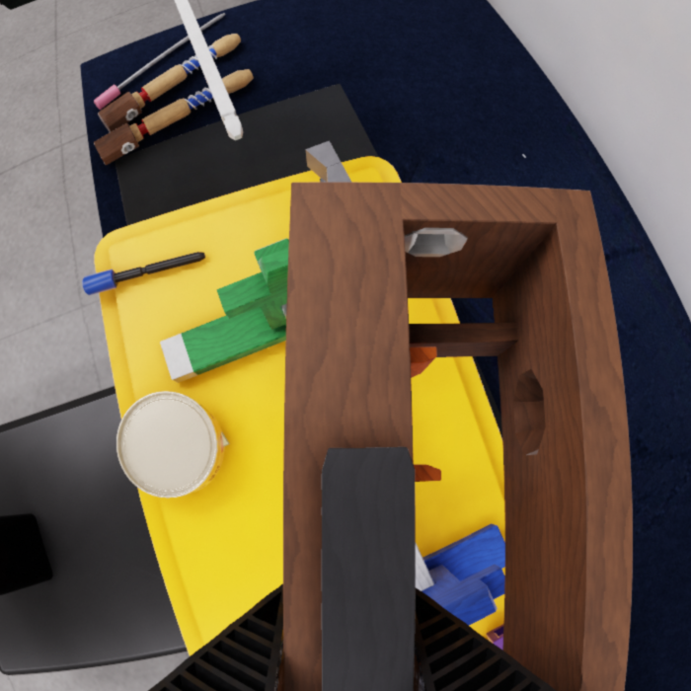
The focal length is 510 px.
> distance from camera to the blue-handled black rod seen at x=105, y=280 in inches? Reply in plain English.
Close to 15 inches.
> For this image, determine the depth of the purple-headed white rod seen at x=212, y=80. [inches] Reply in plain English.
The depth is 11 inches.
> How far away from the viewer does the green trestle seen at x=218, y=345 sit in inches? Reply in plain English.
It's 15 inches away.
> How far is it from the blue-handled black rod seen at x=105, y=280 over to the round can seen at x=185, y=456 in inches? Reply in plain English.
I'd say 6 inches.
> Find the distance between the spot at x=256, y=496 and the camera. [inches] Reply in plain English.
Estimated at 14 inches.
> Camera distance of the round can seen at x=185, y=456 in inches? Reply in plain English.
Depth: 13 inches.
